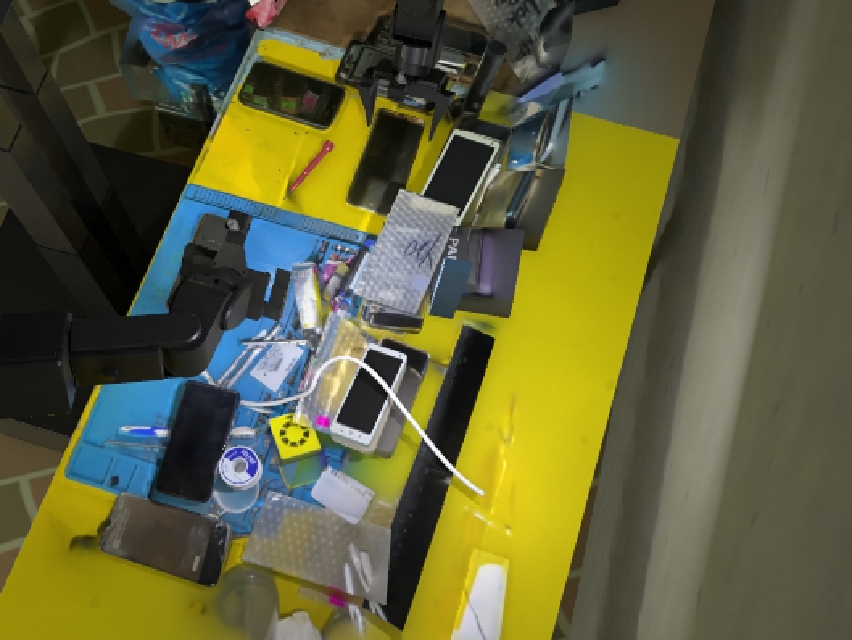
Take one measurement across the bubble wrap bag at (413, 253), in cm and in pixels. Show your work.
Actual size: about 9.4 cm
Edge pixels: (377, 238), (437, 264)
Size in the image = sqrt((437 - 377)^2 + (264 - 238)^2) = 65 px
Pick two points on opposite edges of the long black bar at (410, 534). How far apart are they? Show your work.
Actual size: about 5.7 cm
Edge pixels: (390, 528), (431, 541)
Size in the image = sqrt((431 - 390)^2 + (541 - 528)^2) = 43 px
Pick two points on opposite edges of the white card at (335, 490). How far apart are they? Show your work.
Actual size: about 7.7 cm
Edge pixels: (317, 480), (366, 508)
Size in the image = sqrt((366 - 317)^2 + (508 - 480)^2) = 56 px
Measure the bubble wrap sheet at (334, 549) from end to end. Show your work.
Actual size: about 18.7 cm
Edge pixels: (254, 525), (388, 566)
Size in the image = sqrt((388 - 254)^2 + (566 - 525)^2) = 140 px
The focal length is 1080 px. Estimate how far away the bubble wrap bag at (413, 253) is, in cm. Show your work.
Depth = focal length * actual size / size in the image = 1080 * 9.4 / 65 = 156.2 cm
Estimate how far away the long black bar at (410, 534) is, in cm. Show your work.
Depth = focal length * actual size / size in the image = 1080 * 5.7 / 43 = 143.2 cm
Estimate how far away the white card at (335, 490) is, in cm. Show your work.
Depth = focal length * actual size / size in the image = 1080 * 7.7 / 56 = 148.5 cm
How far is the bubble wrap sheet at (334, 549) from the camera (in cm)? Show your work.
Depth = focal length * actual size / size in the image = 1080 * 18.7 / 140 = 144.3 cm
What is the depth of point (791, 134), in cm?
118.7
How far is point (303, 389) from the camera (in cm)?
148.8
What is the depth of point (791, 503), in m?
0.866
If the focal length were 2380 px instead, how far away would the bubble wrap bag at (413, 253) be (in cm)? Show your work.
Depth = focal length * actual size / size in the image = 2380 * 9.4 / 65 = 344.2 cm
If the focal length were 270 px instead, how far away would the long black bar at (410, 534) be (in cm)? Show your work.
Depth = focal length * actual size / size in the image = 270 * 5.7 / 43 = 35.8 cm
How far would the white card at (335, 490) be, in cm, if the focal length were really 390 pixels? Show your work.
Depth = focal length * actual size / size in the image = 390 * 7.7 / 56 = 53.6 cm
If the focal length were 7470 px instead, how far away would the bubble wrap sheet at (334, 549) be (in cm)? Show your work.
Depth = focal length * actual size / size in the image = 7470 * 18.7 / 140 = 997.8 cm
